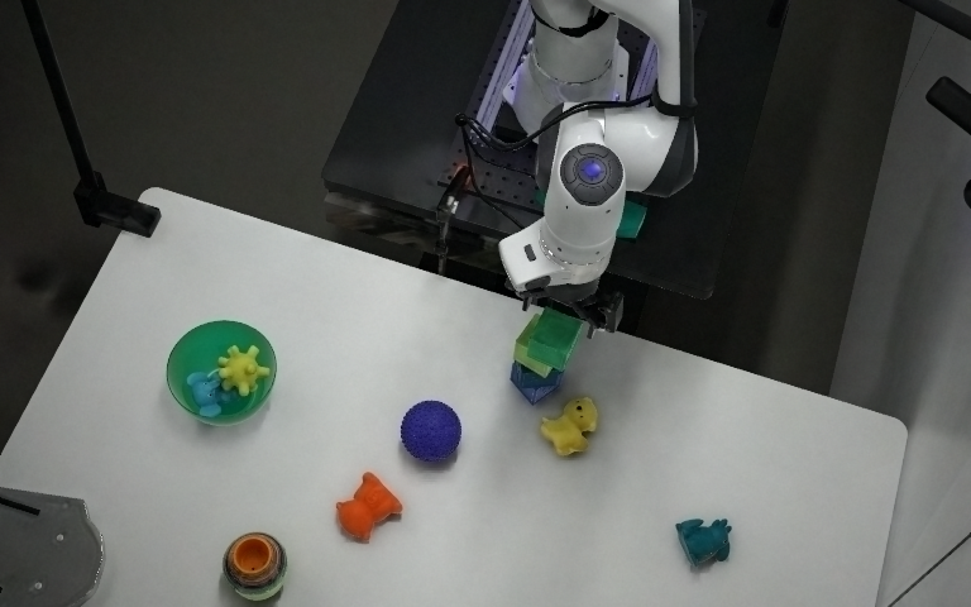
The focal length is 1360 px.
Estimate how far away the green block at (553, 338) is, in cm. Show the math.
Physical size ≈ 7.4 cm
Opposite edges: (543, 362), (565, 313)
Size in the image = √((565 - 543)² + (362 - 313)²) = 54 px
Depth = focal length · physical size / size in the image = 1360 · 7.4 / 54 = 186.4 cm
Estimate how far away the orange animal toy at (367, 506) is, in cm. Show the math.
Physical size ≈ 8.1 cm
Opposite edges: (343, 529), (387, 488)
Size in the image = √((387 - 343)² + (529 - 488)²) = 60 px
Depth = focal length · physical size / size in the image = 1360 · 8.1 / 60 = 183.6 cm
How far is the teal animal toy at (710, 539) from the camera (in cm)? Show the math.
Physical size ≈ 6.5 cm
Opposite edges: (681, 545), (728, 536)
Size in the image = √((728 - 681)² + (545 - 536)²) = 48 px
Depth = focal length · physical size / size in the image = 1360 · 6.5 / 48 = 184.2 cm
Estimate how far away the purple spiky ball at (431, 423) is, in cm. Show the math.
Physical size ≈ 8.3 cm
Opposite edges: (431, 401), (431, 461)
Size in the image = 461 - 401 = 60 px
Depth = focal length · physical size / size in the image = 1360 · 8.3 / 60 = 188.1 cm
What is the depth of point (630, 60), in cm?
207.3
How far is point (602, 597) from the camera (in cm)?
184.3
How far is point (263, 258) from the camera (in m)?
2.06
